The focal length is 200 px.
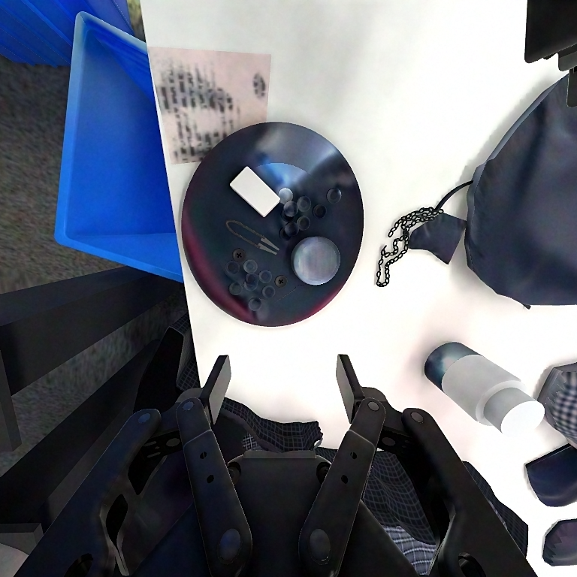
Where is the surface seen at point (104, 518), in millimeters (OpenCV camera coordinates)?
(-62, 78, 66)

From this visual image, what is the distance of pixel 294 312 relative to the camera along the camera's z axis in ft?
0.967

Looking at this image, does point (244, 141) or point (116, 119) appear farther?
point (116, 119)

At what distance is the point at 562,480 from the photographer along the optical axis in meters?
0.444

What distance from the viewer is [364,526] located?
0.063 m

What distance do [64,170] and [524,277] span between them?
812 millimetres

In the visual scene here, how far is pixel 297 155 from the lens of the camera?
0.804 ft

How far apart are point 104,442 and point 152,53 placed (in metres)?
0.898

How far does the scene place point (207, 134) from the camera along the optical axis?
23.3 cm

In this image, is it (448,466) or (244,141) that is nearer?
(448,466)

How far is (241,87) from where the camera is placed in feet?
0.736

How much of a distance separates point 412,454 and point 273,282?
0.745 feet

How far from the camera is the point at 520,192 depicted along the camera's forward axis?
238 millimetres

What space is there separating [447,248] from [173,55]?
419 millimetres

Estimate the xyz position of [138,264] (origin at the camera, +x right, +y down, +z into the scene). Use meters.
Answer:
(-0.346, -0.056, 0.452)

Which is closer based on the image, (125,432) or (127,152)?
(125,432)

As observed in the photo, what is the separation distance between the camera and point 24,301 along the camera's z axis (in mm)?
393
